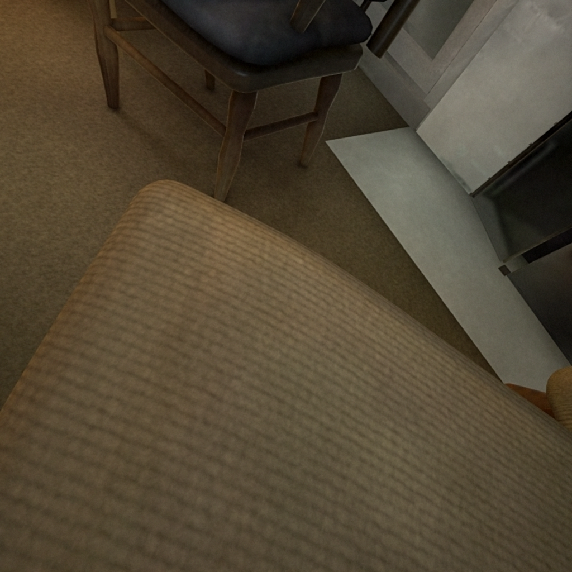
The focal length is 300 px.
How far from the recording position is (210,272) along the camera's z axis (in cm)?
20.4

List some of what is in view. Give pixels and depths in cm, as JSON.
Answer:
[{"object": "wooden chair", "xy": [299, 39], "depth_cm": 43.1}]

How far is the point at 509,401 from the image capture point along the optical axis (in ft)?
0.78

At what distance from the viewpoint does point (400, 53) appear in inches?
44.33

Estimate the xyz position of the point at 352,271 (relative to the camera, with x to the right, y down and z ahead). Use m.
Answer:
(0.169, -0.036, 0.768)

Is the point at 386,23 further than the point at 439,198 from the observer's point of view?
No

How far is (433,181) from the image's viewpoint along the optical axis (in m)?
1.06

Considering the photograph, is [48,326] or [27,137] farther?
[27,137]

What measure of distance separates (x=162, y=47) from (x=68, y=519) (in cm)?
116.7

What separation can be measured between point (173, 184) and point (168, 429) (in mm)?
178

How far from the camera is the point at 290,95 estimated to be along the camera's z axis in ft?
3.32

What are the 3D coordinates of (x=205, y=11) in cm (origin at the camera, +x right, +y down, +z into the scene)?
(-10.4, -35.7, 39.1)

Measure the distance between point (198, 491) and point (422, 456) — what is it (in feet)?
0.45

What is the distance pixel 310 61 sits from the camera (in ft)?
1.64

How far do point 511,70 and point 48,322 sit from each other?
4.354 feet

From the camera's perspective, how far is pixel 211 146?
0.80 metres

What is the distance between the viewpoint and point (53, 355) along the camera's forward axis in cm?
16.3

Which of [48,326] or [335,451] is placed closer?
[335,451]
